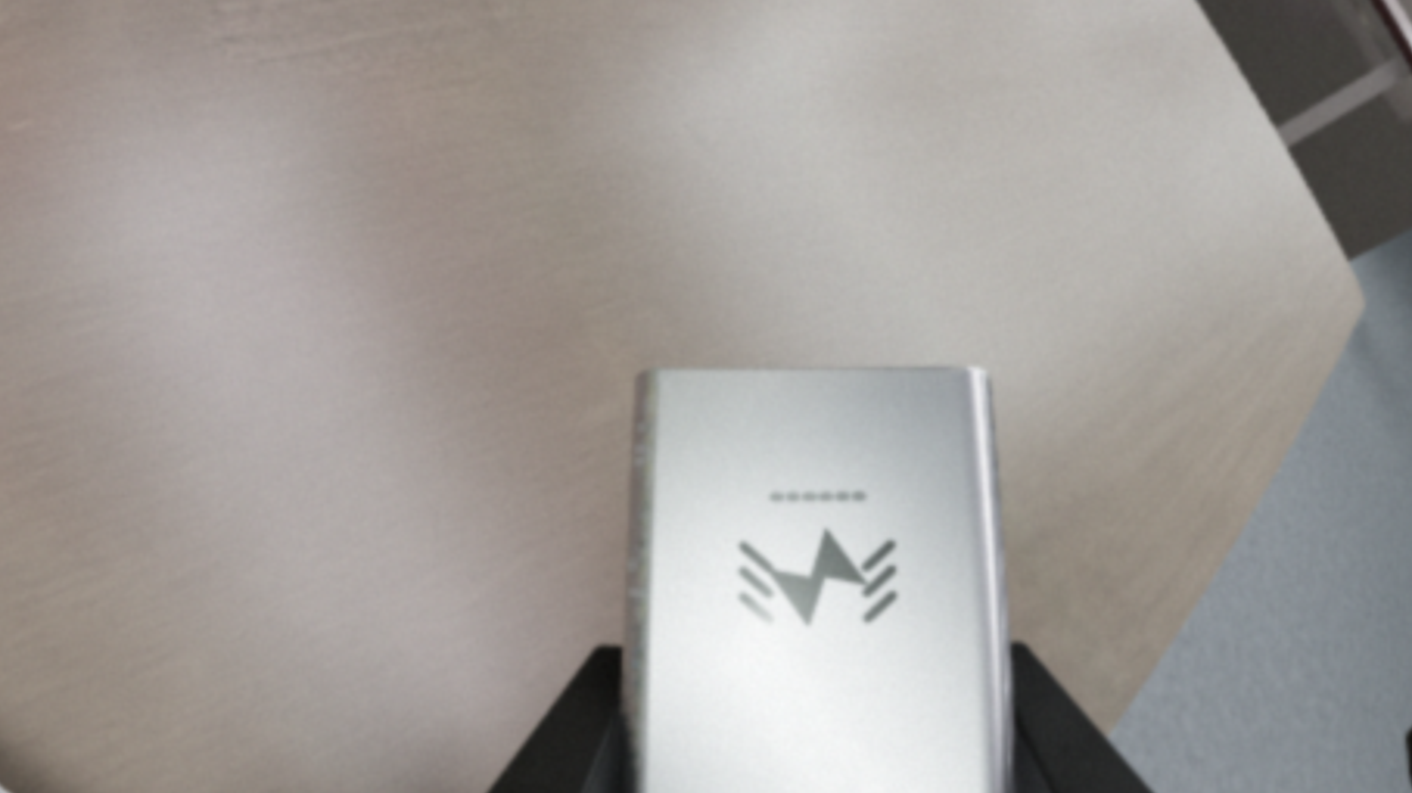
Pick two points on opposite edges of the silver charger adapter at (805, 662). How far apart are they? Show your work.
Real size ≈ 4.1 cm
Edges: (622, 662), (1010, 662)
Apparent size = 1010 - 622 = 388 px
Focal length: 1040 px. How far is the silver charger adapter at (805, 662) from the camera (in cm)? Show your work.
Distance from the camera = focal length × real size / apparent size = 1040 × 4.1 / 388 = 11.0 cm
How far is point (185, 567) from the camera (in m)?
0.162
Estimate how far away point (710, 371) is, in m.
0.119
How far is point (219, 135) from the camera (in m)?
0.199
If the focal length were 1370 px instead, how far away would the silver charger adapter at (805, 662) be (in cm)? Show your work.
Distance from the camera = focal length × real size / apparent size = 1370 × 4.1 / 388 = 14.5 cm
